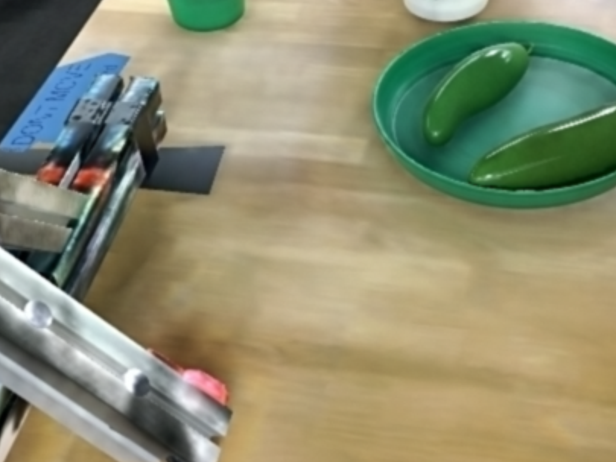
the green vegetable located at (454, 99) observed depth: 78.0 cm.
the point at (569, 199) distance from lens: 72.2 cm.
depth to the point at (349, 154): 78.8 cm.
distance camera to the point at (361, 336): 66.8 cm.
